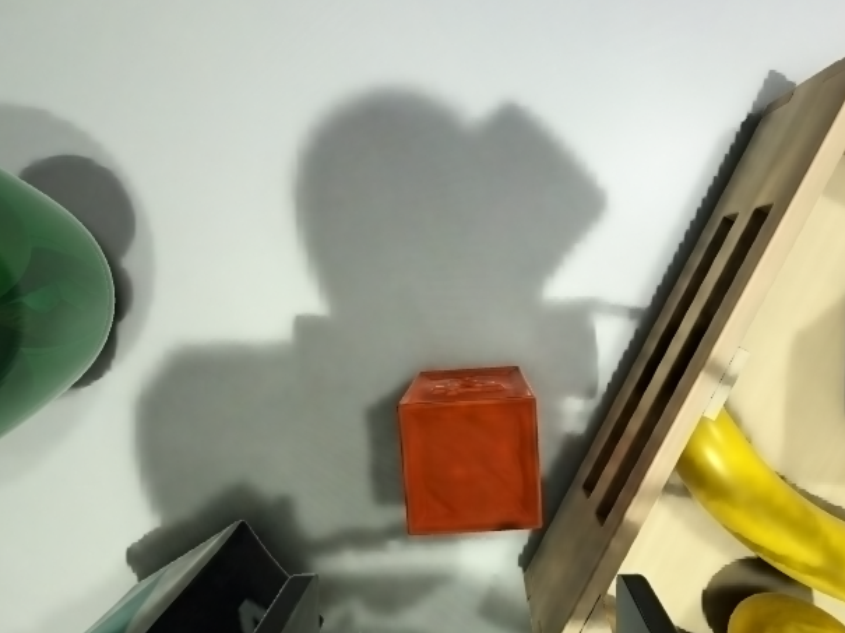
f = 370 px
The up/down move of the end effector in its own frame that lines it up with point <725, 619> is 9.4 cm down.
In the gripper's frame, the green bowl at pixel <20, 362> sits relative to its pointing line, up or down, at 5.8 cm up.
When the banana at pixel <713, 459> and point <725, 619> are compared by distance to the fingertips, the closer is the banana.
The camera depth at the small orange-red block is 14.6 cm.
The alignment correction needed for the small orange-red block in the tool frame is 0.8 cm left and 2.0 cm up.
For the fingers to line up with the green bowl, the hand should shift 16.1 cm left.
